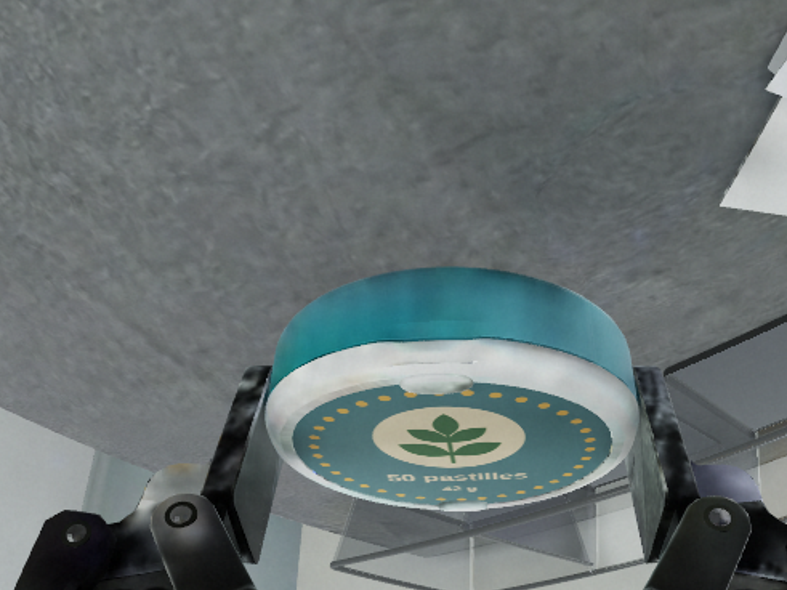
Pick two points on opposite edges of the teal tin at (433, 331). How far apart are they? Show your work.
Real size ≈ 6.5 cm
Opposite edges: (283, 331), (621, 332)
Apparent size = sqrt((621 - 283)^2 + (332 - 331)^2) = 338 px
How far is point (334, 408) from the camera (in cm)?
12.7
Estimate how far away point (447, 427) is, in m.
0.133
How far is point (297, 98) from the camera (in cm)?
20.2
